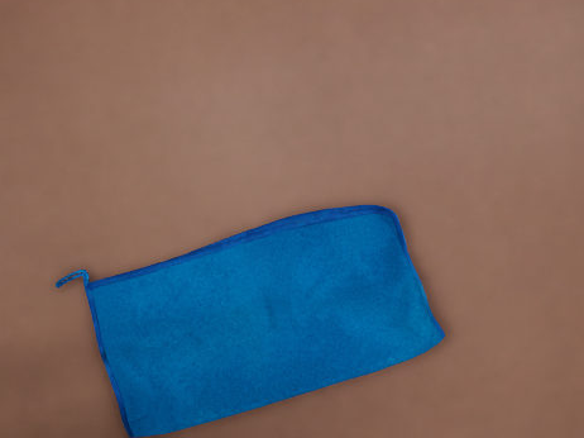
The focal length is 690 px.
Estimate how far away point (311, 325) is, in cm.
62.3
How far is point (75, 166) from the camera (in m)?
0.631
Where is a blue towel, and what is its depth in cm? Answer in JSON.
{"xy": [350, 322], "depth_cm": 62.2}
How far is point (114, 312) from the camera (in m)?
0.628
